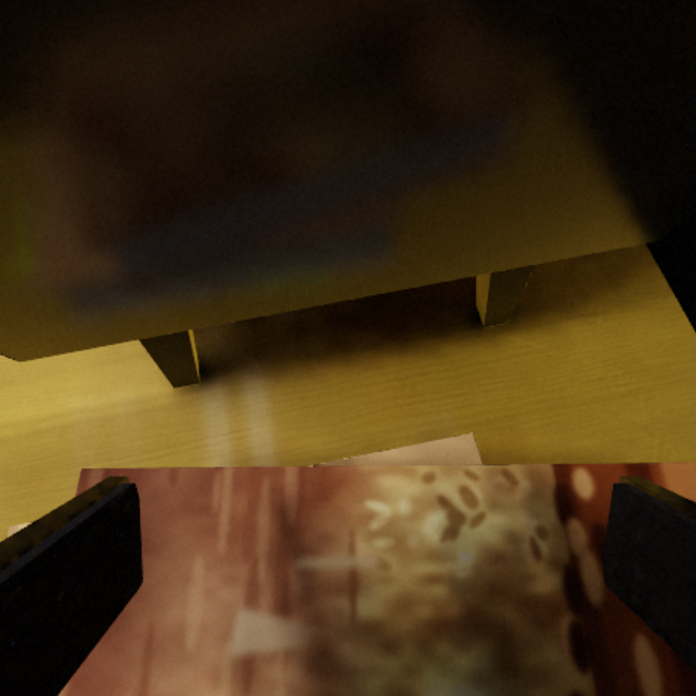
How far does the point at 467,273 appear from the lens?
0.579ft

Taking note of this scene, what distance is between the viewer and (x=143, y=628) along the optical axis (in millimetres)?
118

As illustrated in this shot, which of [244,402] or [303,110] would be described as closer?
[303,110]

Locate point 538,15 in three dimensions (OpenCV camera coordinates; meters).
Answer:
(0.040, -0.069, 0.081)

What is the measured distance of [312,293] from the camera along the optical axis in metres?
0.161

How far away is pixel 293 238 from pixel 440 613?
5.67 inches

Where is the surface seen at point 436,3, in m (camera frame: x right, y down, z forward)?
(0.017, -0.066, 0.075)

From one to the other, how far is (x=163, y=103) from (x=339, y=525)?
0.137 meters

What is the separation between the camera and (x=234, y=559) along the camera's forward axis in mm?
127

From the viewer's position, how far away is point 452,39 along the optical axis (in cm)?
8.2

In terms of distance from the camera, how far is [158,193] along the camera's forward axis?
98 millimetres

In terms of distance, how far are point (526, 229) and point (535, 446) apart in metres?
0.180

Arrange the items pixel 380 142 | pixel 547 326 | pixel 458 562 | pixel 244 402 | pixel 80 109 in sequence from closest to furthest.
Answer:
1. pixel 80 109
2. pixel 380 142
3. pixel 458 562
4. pixel 244 402
5. pixel 547 326

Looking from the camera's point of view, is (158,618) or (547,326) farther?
(547,326)

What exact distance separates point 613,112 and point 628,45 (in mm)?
20

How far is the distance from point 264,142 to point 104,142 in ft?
0.118

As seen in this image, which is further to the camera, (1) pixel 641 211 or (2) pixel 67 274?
(1) pixel 641 211

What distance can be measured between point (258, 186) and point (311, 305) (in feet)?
0.239

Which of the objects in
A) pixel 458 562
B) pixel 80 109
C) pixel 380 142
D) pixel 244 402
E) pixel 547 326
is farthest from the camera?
pixel 547 326

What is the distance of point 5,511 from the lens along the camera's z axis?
0.238 m

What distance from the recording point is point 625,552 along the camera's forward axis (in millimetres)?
66

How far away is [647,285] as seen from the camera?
32.1 centimetres

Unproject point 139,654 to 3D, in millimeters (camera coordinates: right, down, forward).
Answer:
(-74, 109, 115)
